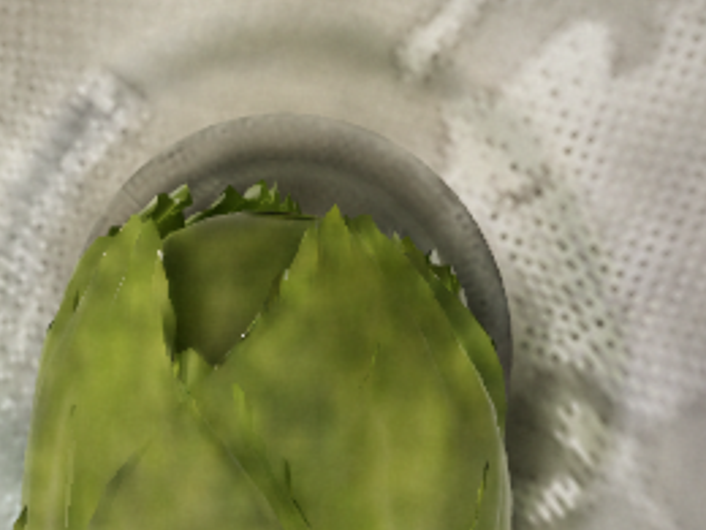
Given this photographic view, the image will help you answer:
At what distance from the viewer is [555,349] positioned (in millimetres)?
298

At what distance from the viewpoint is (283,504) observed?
241 millimetres

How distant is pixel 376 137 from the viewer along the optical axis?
0.998 ft

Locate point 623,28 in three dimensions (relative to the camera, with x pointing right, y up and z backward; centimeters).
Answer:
(4.0, 3.5, -29.1)

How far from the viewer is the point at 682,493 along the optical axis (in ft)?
0.95

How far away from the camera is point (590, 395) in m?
0.30

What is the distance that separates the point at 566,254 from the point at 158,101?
71 mm

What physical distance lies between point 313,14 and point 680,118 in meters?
0.06

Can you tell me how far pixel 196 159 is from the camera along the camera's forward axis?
0.31 m

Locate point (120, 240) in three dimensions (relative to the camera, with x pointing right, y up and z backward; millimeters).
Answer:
(-32, 3, -256)

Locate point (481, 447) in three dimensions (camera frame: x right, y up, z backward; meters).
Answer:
(0.017, -0.025, -0.260)

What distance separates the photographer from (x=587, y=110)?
29.3 centimetres

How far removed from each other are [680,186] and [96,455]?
10.0 cm

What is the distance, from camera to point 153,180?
0.31 metres

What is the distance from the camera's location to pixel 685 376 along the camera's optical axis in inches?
11.41
